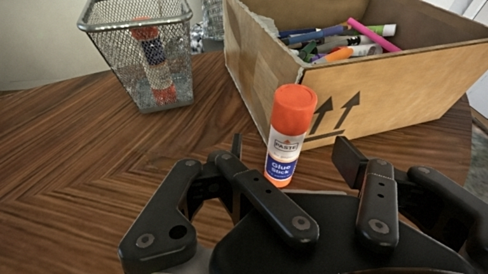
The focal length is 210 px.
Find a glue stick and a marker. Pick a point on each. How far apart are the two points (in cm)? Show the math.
Glue stick: at (284, 146), depth ≈ 15.7 cm
Marker: at (377, 30), depth ≈ 30.1 cm
Difference in the image plane ≈ 22.3 cm
Depth difference = 30.1 − 15.7 = 14.4 cm
Total distance = √(difference in the image plane² + depth difference²) = √(22.3² + 14.4²) = 26.5 cm
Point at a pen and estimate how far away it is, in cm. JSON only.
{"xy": [391, 48], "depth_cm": 28.9}
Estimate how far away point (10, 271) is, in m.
0.15
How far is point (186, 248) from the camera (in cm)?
6.8
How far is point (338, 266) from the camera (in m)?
0.06
